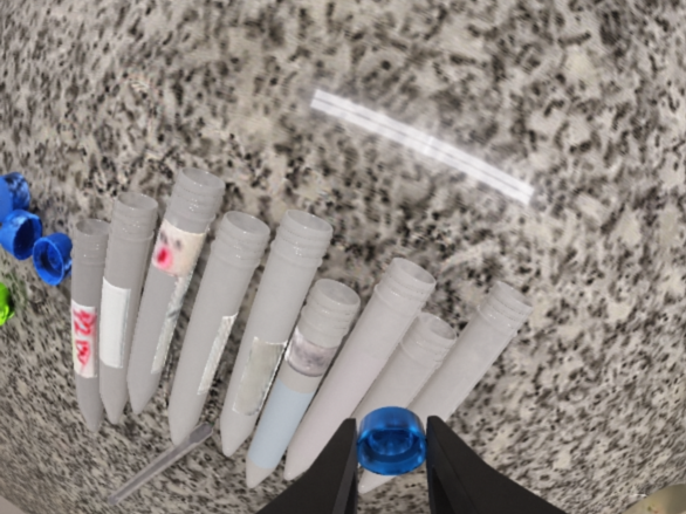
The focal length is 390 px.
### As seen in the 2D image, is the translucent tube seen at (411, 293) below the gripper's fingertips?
No

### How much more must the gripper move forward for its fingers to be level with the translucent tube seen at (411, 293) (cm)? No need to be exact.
Roughly 3cm

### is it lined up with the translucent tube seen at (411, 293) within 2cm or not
No

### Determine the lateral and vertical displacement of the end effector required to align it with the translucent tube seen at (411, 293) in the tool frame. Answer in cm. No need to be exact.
Right 1cm, up 3cm

